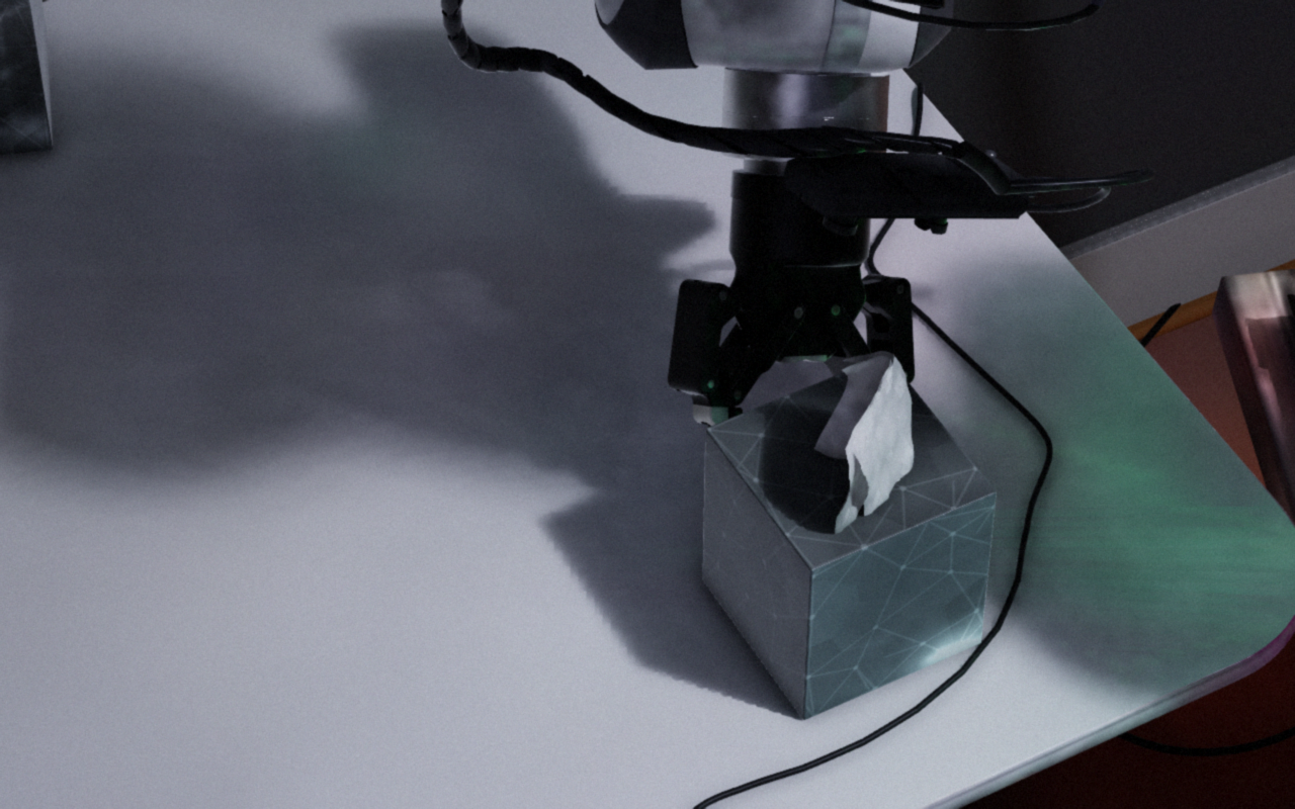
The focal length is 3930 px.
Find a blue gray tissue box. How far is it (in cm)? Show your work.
Position in the image: (895, 577)
Edge pixels: (788, 395), (910, 674)
Size in the image = √((910 − 788)² + (674 − 395)²) = 305 px
Physical size ≈ 16.4 cm
Depth = focal length × physical size / size in the image = 3930 × 16.4 / 305 = 211.3 cm
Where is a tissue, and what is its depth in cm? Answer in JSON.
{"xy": [871, 448], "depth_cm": 196.1}
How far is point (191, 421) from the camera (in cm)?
220.6
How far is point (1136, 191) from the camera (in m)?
3.169
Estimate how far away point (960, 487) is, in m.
2.008
